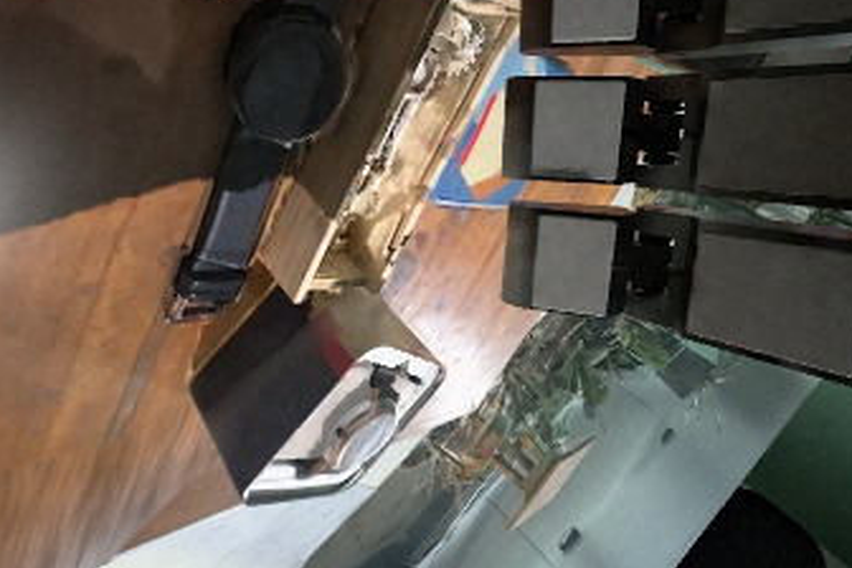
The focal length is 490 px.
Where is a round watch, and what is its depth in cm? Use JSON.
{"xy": [366, 419], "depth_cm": 22.5}
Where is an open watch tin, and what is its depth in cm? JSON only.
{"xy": [272, 366], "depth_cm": 21.6}
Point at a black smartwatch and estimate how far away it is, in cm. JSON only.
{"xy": [292, 69], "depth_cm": 17.3}
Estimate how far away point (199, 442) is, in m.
0.268
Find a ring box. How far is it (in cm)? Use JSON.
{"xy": [376, 115], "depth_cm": 18.5}
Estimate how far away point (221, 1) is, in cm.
15.9
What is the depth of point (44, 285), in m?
0.170
